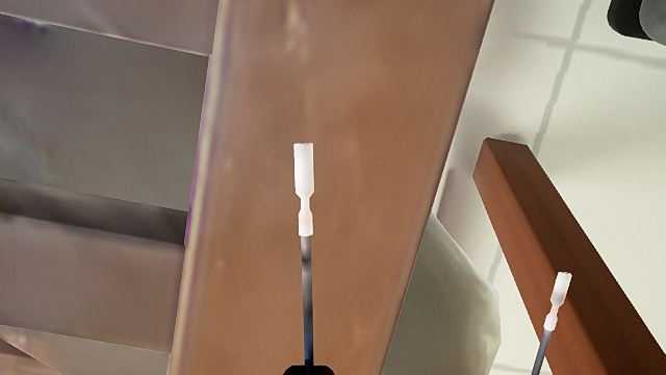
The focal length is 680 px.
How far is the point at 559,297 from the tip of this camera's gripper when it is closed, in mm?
60

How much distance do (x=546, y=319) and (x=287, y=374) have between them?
0.221ft

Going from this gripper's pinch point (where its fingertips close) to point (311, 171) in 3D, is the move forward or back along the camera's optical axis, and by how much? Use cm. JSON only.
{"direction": "back", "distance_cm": 1.9}

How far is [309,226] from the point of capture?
0.097 m

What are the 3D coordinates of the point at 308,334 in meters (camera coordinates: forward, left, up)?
(0.105, 0.004, -0.023)

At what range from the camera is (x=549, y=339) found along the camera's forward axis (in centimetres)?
14.8

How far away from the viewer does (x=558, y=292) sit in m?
0.142

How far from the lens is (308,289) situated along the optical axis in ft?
0.334

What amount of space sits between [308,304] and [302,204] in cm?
1.7

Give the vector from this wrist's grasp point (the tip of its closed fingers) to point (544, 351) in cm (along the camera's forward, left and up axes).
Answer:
(3.5, -5.0, -0.1)

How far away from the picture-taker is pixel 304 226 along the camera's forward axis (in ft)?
0.319

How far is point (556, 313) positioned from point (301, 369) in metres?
0.065

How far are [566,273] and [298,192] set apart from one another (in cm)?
7.3

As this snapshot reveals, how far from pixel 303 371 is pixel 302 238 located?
23 mm

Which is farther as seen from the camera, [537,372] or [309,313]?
[537,372]

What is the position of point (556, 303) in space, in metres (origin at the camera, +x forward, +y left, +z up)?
(0.143, -0.047, -0.025)

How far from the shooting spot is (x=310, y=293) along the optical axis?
0.102 metres

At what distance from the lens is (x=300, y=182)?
94 millimetres

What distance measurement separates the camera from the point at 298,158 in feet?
0.305

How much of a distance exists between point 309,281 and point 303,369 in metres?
0.015

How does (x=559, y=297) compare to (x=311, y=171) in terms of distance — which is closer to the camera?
(x=311, y=171)

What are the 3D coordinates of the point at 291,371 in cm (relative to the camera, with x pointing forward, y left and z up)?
(10.6, 0.6, -2.9)

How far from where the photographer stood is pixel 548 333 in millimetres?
146

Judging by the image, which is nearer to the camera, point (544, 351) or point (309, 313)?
point (309, 313)
